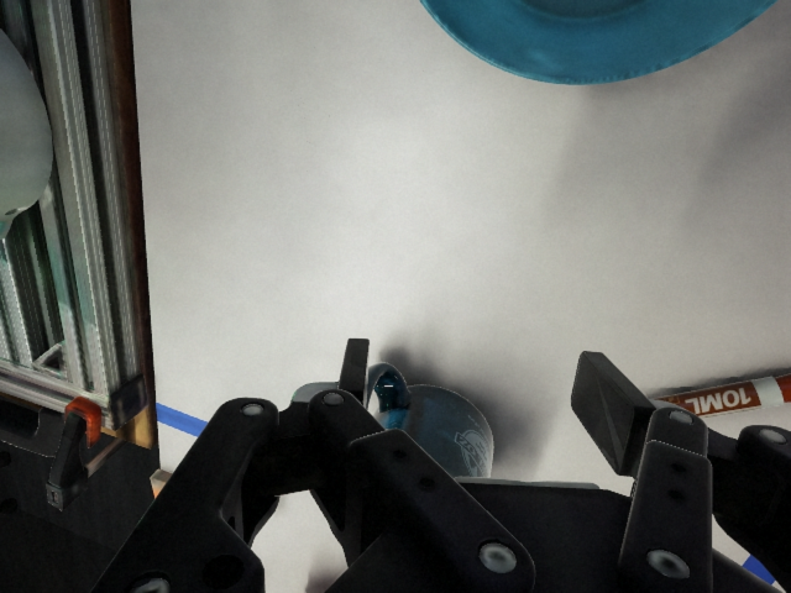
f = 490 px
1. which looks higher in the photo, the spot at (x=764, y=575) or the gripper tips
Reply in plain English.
In the photo, the gripper tips appear higher than the spot at (x=764, y=575).
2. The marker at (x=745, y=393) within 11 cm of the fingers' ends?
Nope
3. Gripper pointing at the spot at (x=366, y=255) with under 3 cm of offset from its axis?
Nope
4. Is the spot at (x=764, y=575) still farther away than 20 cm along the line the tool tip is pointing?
Nope
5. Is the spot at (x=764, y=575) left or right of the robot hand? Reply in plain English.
The spot at (x=764, y=575) lies to the gripper's right.
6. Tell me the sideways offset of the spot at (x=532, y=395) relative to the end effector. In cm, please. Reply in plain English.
The horizontal offset in the image from the tool tip to the spot at (x=532, y=395) is 7.0 cm to the right.
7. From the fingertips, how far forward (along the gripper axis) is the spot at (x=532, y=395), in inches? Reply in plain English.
The spot at (x=532, y=395) lies ahead of the gripper tips, along the gripper axis, by 5.9 in.
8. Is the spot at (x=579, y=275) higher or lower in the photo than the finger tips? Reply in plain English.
In the photo, the spot at (x=579, y=275) appears higher than the finger tips.
